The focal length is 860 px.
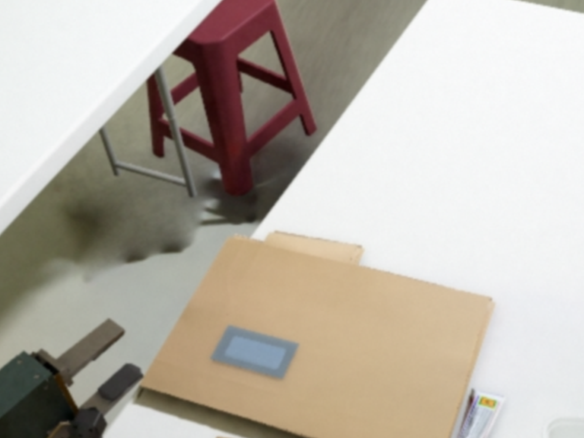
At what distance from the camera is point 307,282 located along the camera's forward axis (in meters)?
1.104

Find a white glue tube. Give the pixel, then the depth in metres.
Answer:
[475, 434], 0.927 metres

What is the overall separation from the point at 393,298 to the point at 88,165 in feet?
5.335

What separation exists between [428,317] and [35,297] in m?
1.395

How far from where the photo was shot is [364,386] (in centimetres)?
98.7

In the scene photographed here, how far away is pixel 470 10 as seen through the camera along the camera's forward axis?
1519 mm

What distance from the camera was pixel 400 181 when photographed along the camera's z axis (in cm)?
123.7

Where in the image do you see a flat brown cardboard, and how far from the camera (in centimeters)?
[381, 390], 98.0 centimeters

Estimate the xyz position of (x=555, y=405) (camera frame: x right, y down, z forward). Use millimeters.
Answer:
(298, 211, 958)

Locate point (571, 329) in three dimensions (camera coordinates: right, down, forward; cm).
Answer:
(33.9, 13.4, 102.6)

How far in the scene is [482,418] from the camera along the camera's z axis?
944 mm

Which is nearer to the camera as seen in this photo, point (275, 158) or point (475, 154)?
point (475, 154)

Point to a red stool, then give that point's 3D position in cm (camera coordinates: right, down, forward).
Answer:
(216,91), at (-18.6, -31.8, 215.7)

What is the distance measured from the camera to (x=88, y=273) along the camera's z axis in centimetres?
221.7

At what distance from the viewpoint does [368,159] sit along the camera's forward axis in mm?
1276

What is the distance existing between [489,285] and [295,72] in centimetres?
136.7

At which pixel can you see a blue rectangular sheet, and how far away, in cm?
(247, 355), 103.3 cm

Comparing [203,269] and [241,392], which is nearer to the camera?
[241,392]

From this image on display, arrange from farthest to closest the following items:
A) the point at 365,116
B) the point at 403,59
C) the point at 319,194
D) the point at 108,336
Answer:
1. the point at 403,59
2. the point at 365,116
3. the point at 319,194
4. the point at 108,336

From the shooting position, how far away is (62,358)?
0.842 metres

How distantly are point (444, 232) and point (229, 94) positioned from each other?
3.681 feet
